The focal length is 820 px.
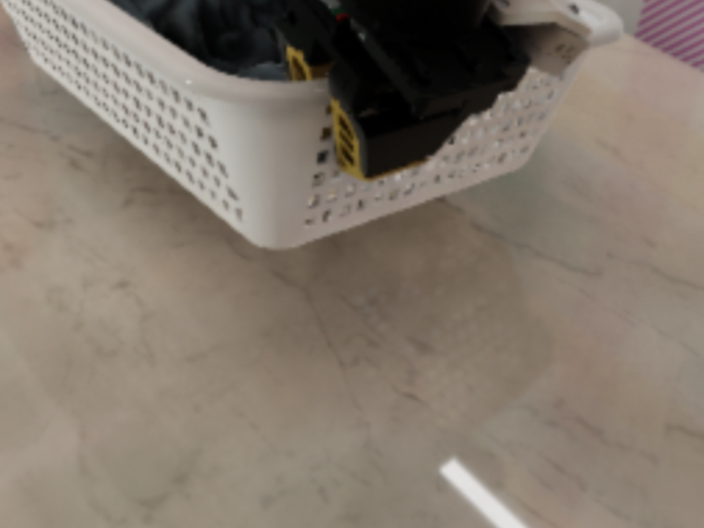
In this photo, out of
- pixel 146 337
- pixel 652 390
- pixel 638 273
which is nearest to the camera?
pixel 652 390

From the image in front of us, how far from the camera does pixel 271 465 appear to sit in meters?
0.387

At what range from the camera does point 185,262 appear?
0.494 metres

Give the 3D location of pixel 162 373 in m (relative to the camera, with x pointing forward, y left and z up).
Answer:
(0.431, 0.085, -0.052)

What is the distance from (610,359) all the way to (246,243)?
222mm

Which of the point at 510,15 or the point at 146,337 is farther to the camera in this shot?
the point at 146,337

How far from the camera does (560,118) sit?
0.632 m

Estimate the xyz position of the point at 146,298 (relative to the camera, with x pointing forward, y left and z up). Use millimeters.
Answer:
(472, 101, -17)

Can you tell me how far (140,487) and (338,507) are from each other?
0.269 ft

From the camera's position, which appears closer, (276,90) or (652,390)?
(276,90)

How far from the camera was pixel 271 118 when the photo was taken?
1.138ft

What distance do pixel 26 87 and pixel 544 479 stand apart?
465 millimetres

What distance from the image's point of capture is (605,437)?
1.279 ft

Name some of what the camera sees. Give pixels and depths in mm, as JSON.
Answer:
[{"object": "white plastic basket", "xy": [279, 168], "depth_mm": 371}]

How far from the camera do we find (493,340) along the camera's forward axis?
44.3 centimetres

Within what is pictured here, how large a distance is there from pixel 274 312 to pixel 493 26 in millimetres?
212

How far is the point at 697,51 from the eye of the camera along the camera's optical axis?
73.1cm

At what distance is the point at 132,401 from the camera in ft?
1.372
